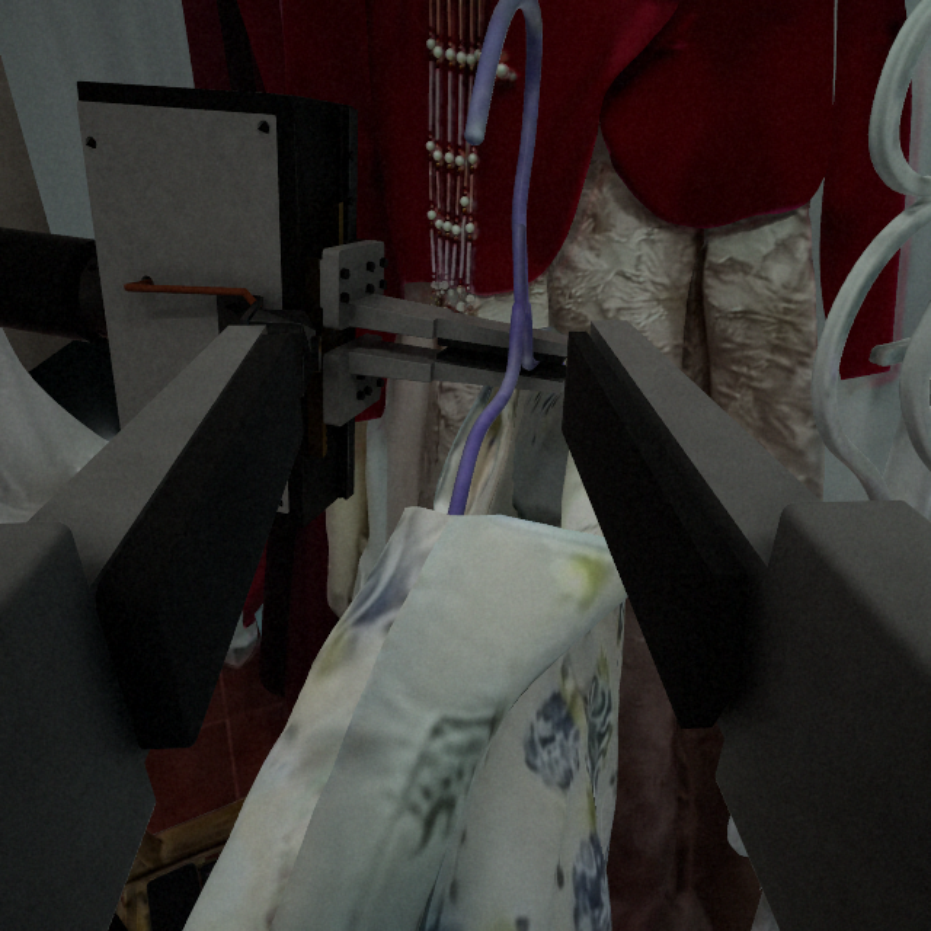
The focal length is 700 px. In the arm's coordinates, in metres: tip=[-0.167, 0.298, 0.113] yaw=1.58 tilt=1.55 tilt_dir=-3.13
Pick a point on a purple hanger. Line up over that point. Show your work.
Purple hanger: pixel (458, 498)
Where the gripper would land: below the image
Gap right in the image ≈ 0.005 m
Gap up in the image ≈ 0.077 m
Image right, in the arm's axes = (cos(yaw), sin(yaw)) = (cos(1.58), sin(1.58)) = (-0.009, 1.000)
Image up, in the arm's axes = (-sin(yaw), cos(yaw)) = (-1.000, -0.009)
Move = gap right × image right + gap up × image up = 0.005 × (-0.009, 1.000) + 0.077 × (-1.000, -0.009) = (-0.077, 0.004) m
New position = tip + move = (-0.167, 0.298) + (-0.077, 0.004) = (-0.244, 0.302) m
Distance to move = √((-0.077)² + 0.004²) = 0.077 m
Lined up to begin with (within 0.02 m)? 0.077 ≥ 0.02, so no
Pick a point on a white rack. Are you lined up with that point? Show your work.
White rack: pixel (906, 457)
Where the gripper would land: below the image
Gap right in the image ≈ 0.273 m
Gap up in the image ≈ 0.273 m
Image right, in the arm's axes = (cos(yaw), sin(yaw)) = (cos(1.58), sin(1.58)) = (-0.009, 1.000)
Image up, in the arm's axes = (-sin(yaw), cos(yaw)) = (-1.000, -0.009)
Move = gap right × image right + gap up × image up = 0.273 × (-0.009, 1.000) + 0.273 × (-1.000, -0.009) = (-0.275, 0.271) m
New position = tip + move = (-0.167, 0.298) + (-0.275, 0.271) = (-0.442, 0.569) m
Distance to move = √((-0.275)² + 0.271²) = 0.386 m
Lined up (within 0.02 m)? 0.386 ≥ 0.02, so no
